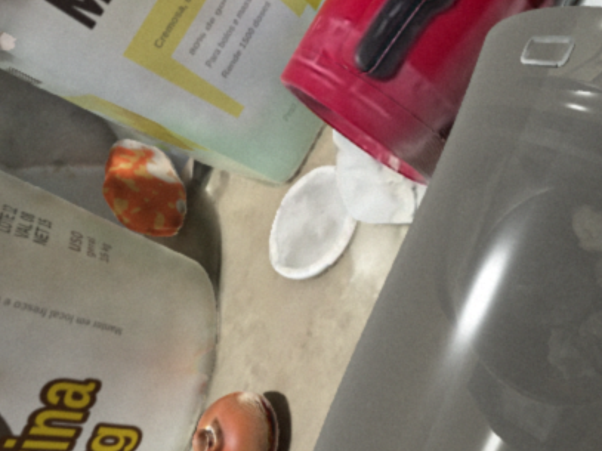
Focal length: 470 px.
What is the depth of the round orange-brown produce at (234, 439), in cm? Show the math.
Actual span ~ 4.7 cm
Edge pixels: (194, 439), (277, 439)
Span in pixels = 277 - 194 = 83 px
Distance from the camera = focal length * actual span / span in pixels = 470 * 4.7 / 83 = 26.6 cm
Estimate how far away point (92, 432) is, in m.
0.286
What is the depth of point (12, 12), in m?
0.249
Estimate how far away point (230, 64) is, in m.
0.330
